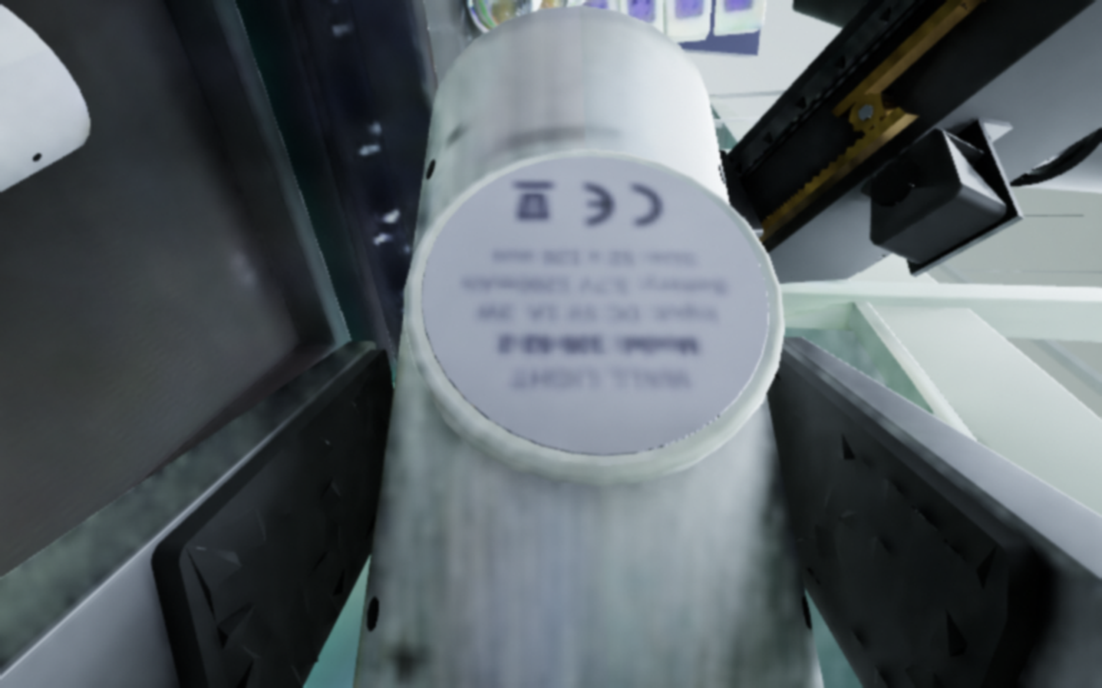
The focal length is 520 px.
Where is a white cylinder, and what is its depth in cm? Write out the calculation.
Position in the image: (632, 500)
Endpoints: (398, 346), (782, 346)
Size in the image = 782 - 398 = 384 px
Physical size ≈ 3.7 cm
Distance = focal length · physical size / size in the image = 520 · 3.7 / 384 = 5.0 cm
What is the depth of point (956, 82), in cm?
13.3
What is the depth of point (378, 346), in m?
0.388
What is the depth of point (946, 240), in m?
0.135
